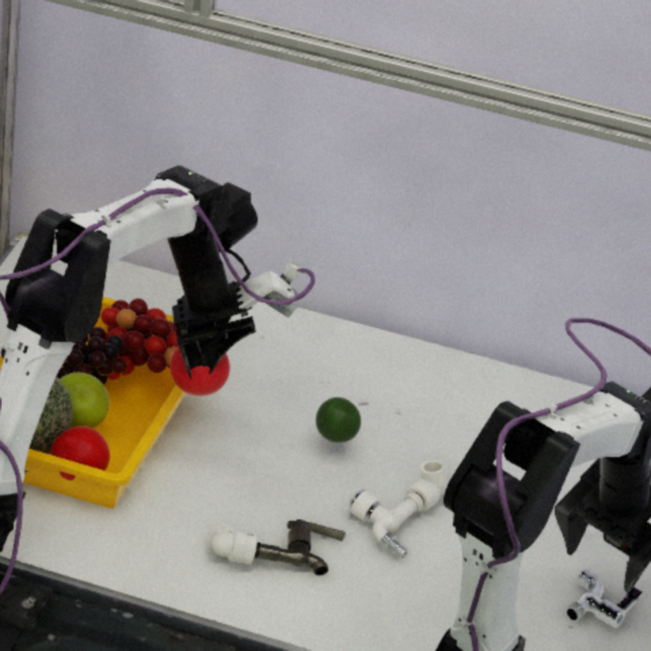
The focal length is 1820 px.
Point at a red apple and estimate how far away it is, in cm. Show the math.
Pixel: (64, 446)
Edge pixels: (57, 437), (109, 452)
Size in the image = sqrt((109 - 57)^2 + (452 - 437)^2) = 54 px
Actual size ≈ 6.9 cm
Depth = focal length * actual size / size in the image = 1820 * 6.9 / 54 = 232.6 cm
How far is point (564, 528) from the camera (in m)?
2.18
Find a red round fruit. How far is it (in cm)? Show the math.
Pixel: (205, 381)
Edge pixels: (169, 368), (227, 376)
Size in the image = sqrt((227 - 169)^2 + (376 - 368)^2) = 59 px
Actual size ≈ 7.5 cm
Depth = focal length * actual size / size in the image = 1820 * 7.5 / 59 = 231.4 cm
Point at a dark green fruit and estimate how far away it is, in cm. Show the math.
Pixel: (334, 422)
Edge pixels: (338, 397), (338, 443)
Size in the image = 443 - 397 = 46 px
Actual size ≈ 6.1 cm
Depth = focal length * actual size / size in the image = 1820 * 6.1 / 46 = 241.3 cm
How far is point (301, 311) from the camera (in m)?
2.75
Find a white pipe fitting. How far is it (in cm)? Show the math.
Pixel: (242, 544)
Edge pixels: (208, 535), (255, 551)
Size in the image = sqrt((255 - 208)^2 + (551 - 535)^2) = 50 px
Actual size ≈ 6.3 cm
Depth = focal length * actual size / size in the image = 1820 * 6.3 / 50 = 229.3 cm
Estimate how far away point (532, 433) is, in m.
1.84
